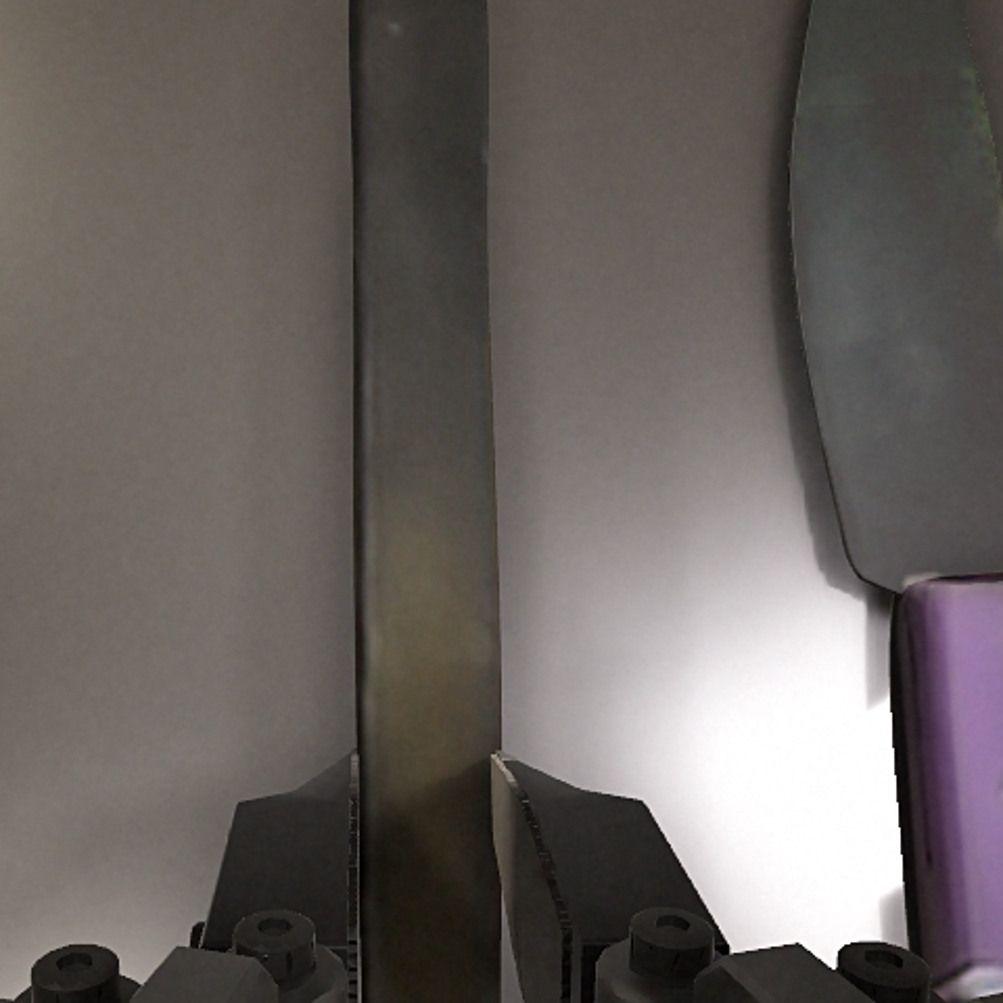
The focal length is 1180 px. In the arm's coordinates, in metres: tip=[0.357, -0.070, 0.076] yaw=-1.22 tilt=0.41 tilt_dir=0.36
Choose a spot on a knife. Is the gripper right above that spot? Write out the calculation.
Knife: pixel (891, 352)
Going straight down, the gripper lands at: (411, 771)
Gap right in the picture ≈ 0.079 m
Gap up in the picture ≈ 0.067 m
Picture right, in the arm's axes = (cos(yaw), sin(yaw)) = (cos(-1.22), sin(-1.22)) = (0.344, -0.939)
Picture up, in the arm's axes = (-sin(yaw), cos(yaw)) = (0.939, 0.344)
Move = gap right × picture right + gap up × picture up = 0.079 × (0.344, -0.939) + 0.067 × (0.939, 0.344) = (0.090, -0.051) m
New position = tip + move = (0.357, -0.070) + (0.090, -0.051) = (0.447, -0.121) m
Distance to move = √(0.090² + (-0.051)²) = 0.103 m
Lined up (within 0.02 m)? 0.103 ≥ 0.02, so no
